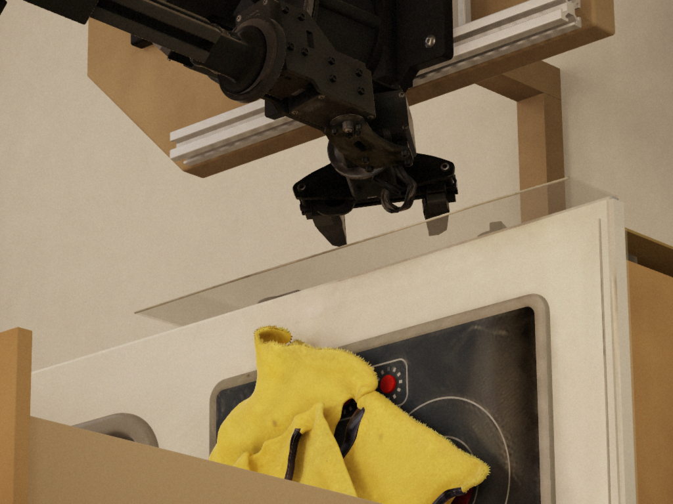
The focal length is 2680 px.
Prompt: For my depth test, please say which of the yellow cloth at [295, 427] and the spot at [245, 501] is the farther object. Answer in a sentence.
Response: The yellow cloth at [295, 427] is the farther one.

Prompt: In the actual world, the yellow cloth at [295, 427] is how far from the spot at [215, 464]? Answer in a sentence.
Response: I'd say 34 centimetres.

Prompt: When you look at this photo, can you tell me which of the two, the spot at [215, 464] or the spot at [269, 454], is positioned farther away from the camera that took it? Answer in a sentence.
Response: The spot at [269, 454], it's more distant.

Prompt: depth from camera for the spot at [165, 68]
Tell me briefly.
Response: Roughly 189 centimetres from the viewpoint.

Prompt: Please determine how far apart the spot at [269, 454] and the spot at [442, 501] are. Tell me briefly.
Response: Somewhere around 15 centimetres.

Prompt: How far back from the lens is the spot at [441, 325]? Answer in a sentence.
Response: I'd say 163 centimetres.

